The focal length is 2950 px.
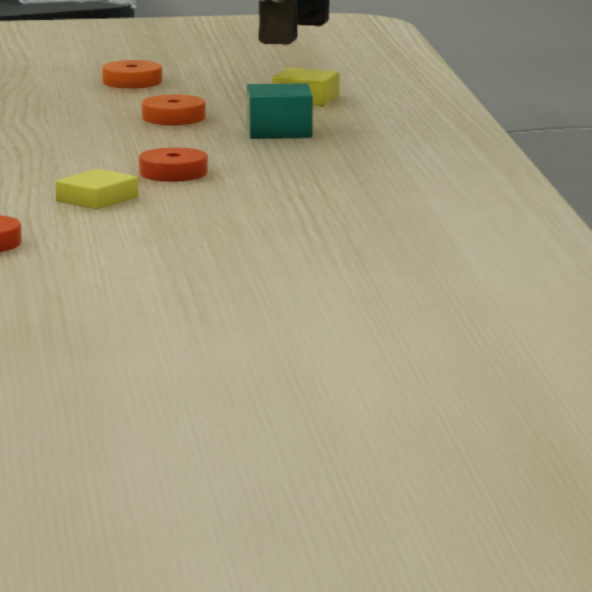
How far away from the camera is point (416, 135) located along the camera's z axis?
5.334ft

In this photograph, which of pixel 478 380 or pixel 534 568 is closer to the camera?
pixel 534 568

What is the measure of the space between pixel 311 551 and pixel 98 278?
35.6cm

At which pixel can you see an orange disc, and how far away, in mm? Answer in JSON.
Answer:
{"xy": [171, 162], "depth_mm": 1523}

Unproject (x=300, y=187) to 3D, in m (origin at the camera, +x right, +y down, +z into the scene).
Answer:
(0.002, -0.056, 1.514)

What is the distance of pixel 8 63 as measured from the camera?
1813mm

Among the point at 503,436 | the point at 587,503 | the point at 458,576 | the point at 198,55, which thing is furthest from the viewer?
the point at 198,55

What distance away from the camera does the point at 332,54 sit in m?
1.84

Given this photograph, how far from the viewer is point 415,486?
1085mm

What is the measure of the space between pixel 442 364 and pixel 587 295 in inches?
4.89

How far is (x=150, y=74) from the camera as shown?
1.74 meters

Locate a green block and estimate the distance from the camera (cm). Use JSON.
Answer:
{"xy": [283, 100], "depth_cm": 161.1}

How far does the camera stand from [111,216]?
1.46m

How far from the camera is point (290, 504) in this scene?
106.7cm

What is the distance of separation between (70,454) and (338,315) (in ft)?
0.69

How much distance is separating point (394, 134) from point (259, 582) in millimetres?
664

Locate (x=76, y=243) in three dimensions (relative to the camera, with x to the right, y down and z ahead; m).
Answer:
(-0.105, -0.025, 1.409)

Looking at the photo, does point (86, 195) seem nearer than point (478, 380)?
No

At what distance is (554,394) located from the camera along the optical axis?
1188mm
